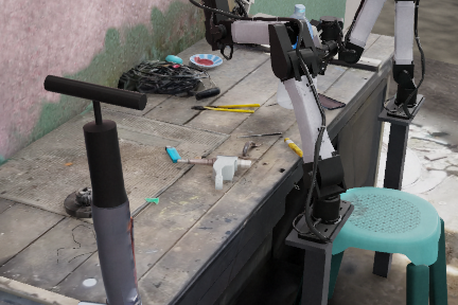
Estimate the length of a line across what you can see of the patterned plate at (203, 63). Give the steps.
Actual size ≈ 10.7 cm
Opposite edges: (190, 60), (222, 60)
Size in pixels = 222 − 190 = 32 px
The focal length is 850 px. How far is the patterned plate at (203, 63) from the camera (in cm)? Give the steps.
Distance from the camera = focal length × actual size ÷ size in pixels = 850 × 10.7 ÷ 32 = 284.2 cm
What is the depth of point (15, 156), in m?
2.210
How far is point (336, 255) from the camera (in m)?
2.611
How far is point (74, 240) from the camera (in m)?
1.854
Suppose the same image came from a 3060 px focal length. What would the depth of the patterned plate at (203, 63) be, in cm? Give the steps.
Distance from the camera = focal length × actual size ÷ size in pixels = 3060 × 10.7 ÷ 32 = 1023.2 cm
